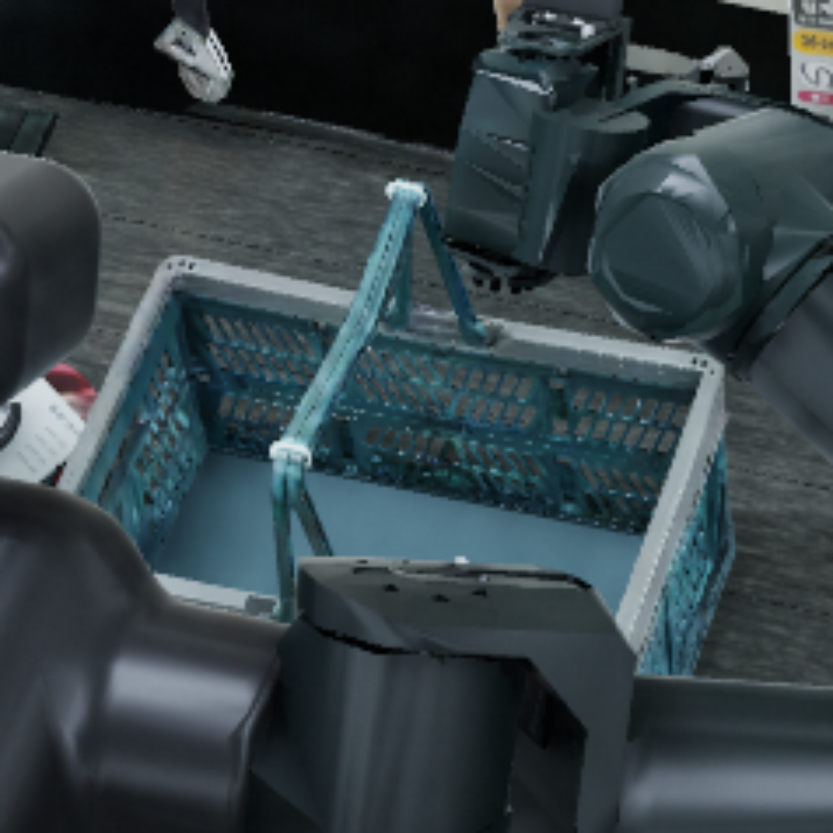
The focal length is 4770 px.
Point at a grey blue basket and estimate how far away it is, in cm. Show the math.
Location: (218, 488)
Edge pixels: (108, 368), (723, 455)
Size in pixels = sqrt((723 - 108)^2 + (455 - 368)^2) = 621 px
Actual size: about 31.1 cm
Distance from the camera = focal length * actual size / size in pixels = 4770 * 31.1 / 621 = 238.9 cm
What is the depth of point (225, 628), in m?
1.656
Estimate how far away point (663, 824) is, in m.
1.649
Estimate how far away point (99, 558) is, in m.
1.663
